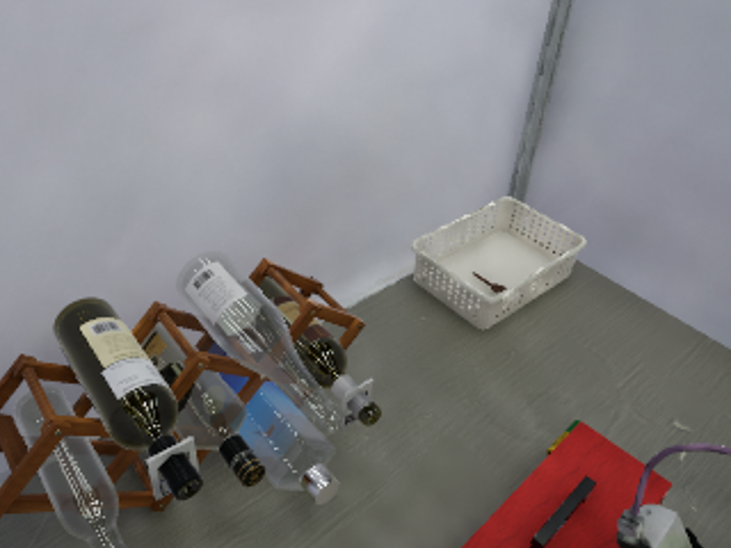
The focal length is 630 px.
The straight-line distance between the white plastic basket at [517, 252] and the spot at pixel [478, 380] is 38 cm.
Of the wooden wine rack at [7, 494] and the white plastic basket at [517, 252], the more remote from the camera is the white plastic basket.
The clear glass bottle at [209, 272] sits 80 cm from the camera.
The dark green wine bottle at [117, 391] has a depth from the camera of 66 cm.
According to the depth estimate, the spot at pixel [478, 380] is 104 cm from the camera.
